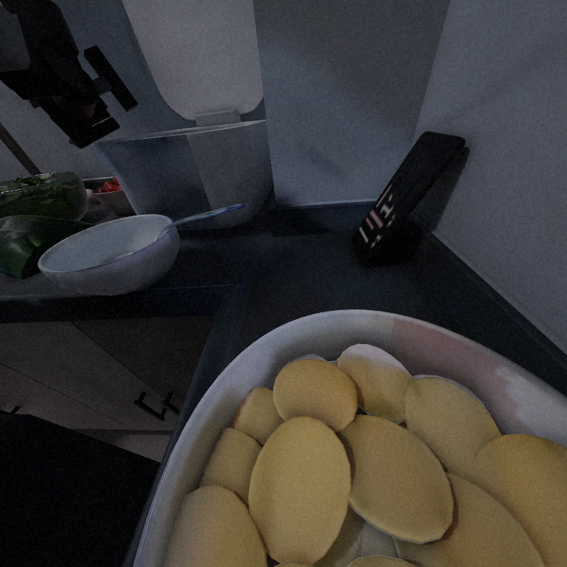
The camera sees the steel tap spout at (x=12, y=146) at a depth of five hundred twenty-two millimetres.
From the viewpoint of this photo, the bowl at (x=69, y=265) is two hundred seventy-two millimetres away.
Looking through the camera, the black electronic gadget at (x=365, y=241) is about two hundred eighty-two millimetres away.
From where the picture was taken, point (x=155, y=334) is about three hundred forty-eight millimetres away.
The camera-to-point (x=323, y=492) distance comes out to eighty-three millimetres.
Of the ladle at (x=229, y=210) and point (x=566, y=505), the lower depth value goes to point (x=566, y=505).
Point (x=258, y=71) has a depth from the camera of four hundred thirty-five millimetres.
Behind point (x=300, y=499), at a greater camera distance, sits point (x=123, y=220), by two hundred thirty-seven millimetres.
